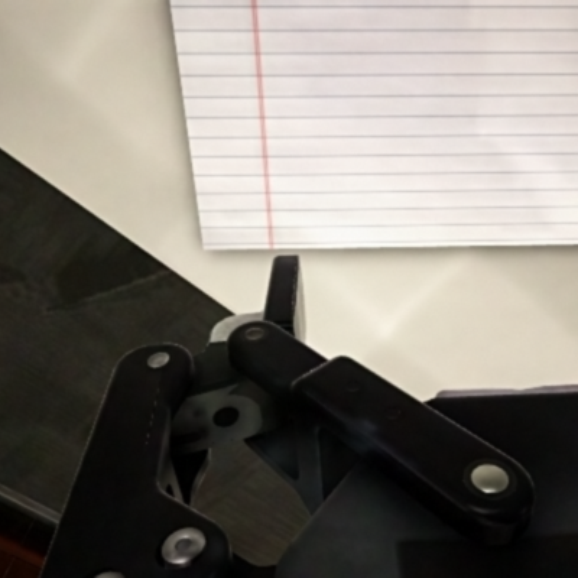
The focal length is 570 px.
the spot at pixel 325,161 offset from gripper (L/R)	3.8 cm to the left
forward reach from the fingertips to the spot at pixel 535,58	10.2 cm
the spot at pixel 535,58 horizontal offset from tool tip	5.2 cm to the right
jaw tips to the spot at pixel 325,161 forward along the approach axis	10.2 cm
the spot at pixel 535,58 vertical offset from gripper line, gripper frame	4.3 cm up
